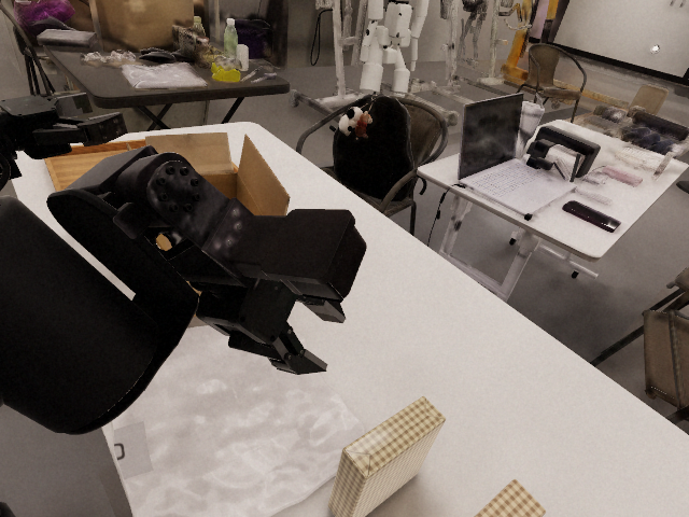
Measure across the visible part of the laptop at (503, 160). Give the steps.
Physical size ≈ 36.9 cm
Edges: (471, 103), (533, 212)
Apparent size = √((533 - 471)² + (212 - 103)²) = 125 px
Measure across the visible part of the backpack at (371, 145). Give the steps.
Physical size ≈ 39.4 cm
Edges: (367, 95), (376, 198)
Apparent size = √((376 - 367)² + (198 - 95)²) = 103 px
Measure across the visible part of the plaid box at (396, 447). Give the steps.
Physical size ≈ 13.8 cm
Edges: (327, 504), (440, 412)
Apparent size = √((440 - 327)² + (504 - 412)²) = 146 px
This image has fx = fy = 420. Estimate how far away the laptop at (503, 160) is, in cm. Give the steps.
Distance = focal length · physical size / apparent size = 420 · 36.9 / 125 = 124.0 cm
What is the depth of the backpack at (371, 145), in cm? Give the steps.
Distance = focal length · physical size / apparent size = 420 · 39.4 / 103 = 160.7 cm
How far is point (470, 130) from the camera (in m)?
1.267
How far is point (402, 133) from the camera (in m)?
1.571
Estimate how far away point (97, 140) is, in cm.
50.9
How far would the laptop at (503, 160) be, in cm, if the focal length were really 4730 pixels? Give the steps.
Distance = focal length · physical size / apparent size = 4730 · 36.9 / 125 = 1396.3 cm
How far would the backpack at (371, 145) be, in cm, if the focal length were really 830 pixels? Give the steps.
Distance = focal length · physical size / apparent size = 830 · 39.4 / 103 = 317.5 cm
